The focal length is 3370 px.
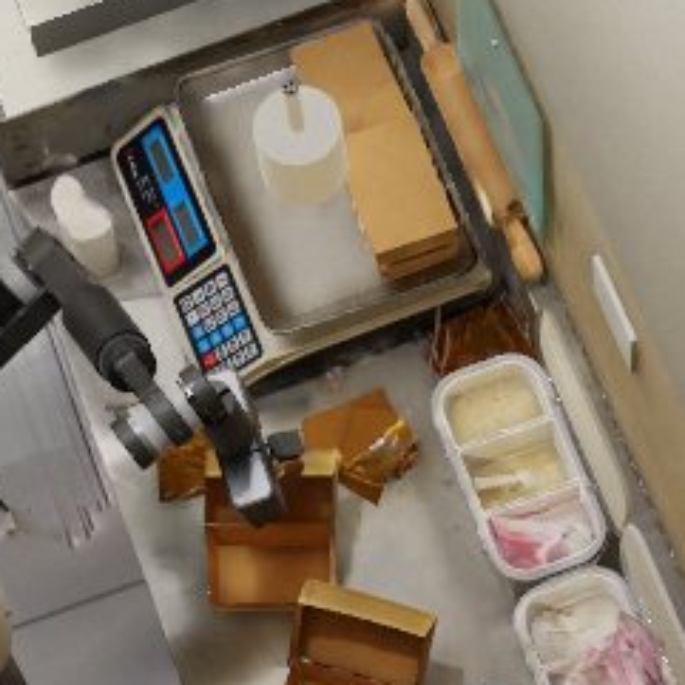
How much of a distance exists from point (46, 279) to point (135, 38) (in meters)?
0.669

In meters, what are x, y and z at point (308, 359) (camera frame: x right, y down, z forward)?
(-0.038, 0.019, 3.727)

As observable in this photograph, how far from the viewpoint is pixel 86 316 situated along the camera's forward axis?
10.976 feet

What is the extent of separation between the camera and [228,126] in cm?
374.5

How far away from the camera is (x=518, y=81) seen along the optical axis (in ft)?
10.916

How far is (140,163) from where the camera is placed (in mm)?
3793

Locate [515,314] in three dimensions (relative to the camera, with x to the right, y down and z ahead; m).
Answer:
(0.192, -0.031, 3.725)

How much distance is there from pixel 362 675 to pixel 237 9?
0.907 metres

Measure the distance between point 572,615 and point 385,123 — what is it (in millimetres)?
561

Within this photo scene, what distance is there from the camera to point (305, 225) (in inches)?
145.30

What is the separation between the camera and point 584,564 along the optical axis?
355.3cm

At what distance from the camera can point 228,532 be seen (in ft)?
11.920

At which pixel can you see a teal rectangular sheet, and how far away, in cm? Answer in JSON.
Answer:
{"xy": [487, 61], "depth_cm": 346.0}

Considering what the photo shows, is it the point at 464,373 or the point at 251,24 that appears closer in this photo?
the point at 464,373

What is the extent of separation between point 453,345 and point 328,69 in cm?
33.3

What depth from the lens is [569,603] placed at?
11.709 ft
